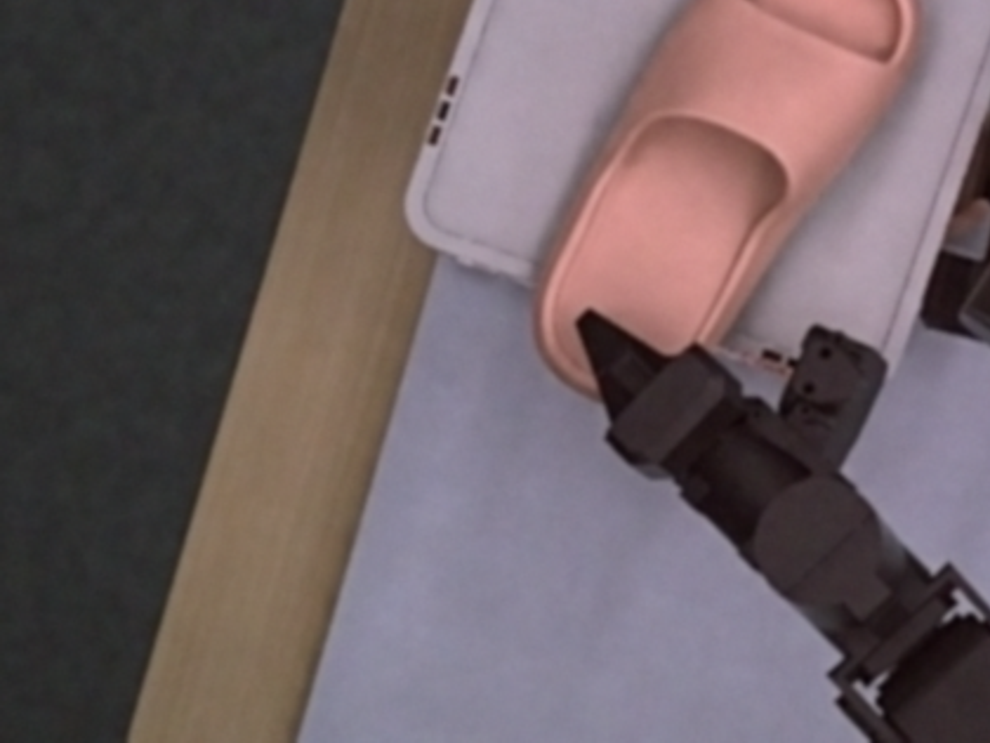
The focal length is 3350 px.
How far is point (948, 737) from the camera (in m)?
1.500
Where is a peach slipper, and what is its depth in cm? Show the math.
Position in the image: (809, 60)
Edge pixels: (629, 99), (798, 221)
Apparent size = sqrt((798 - 629)^2 + (221 - 99)^2) = 208 px
Actual size ≈ 10.2 cm
Depth = focal length * actual size / apparent size = 3350 * 10.2 / 208 = 164.3 cm
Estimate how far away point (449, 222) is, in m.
1.663
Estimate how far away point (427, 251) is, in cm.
185.4
